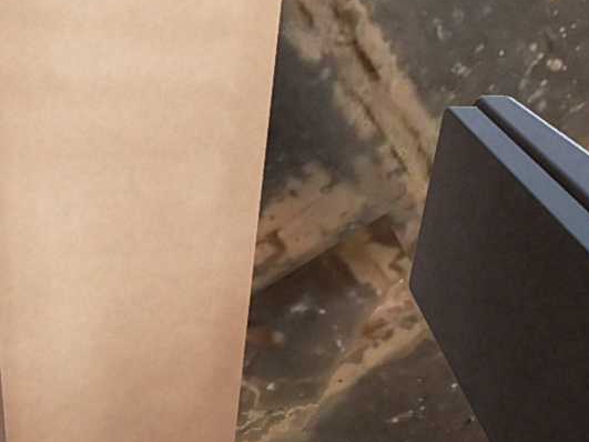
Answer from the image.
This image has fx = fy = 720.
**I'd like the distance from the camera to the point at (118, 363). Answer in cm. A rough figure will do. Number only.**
7

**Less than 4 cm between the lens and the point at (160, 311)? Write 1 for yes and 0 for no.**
0

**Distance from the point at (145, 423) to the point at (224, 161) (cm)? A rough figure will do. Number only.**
3

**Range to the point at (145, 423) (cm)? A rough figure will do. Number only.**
8

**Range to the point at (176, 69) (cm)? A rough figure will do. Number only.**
6

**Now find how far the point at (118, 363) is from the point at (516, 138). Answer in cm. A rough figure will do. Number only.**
4

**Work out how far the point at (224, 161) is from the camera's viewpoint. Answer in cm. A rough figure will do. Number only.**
7

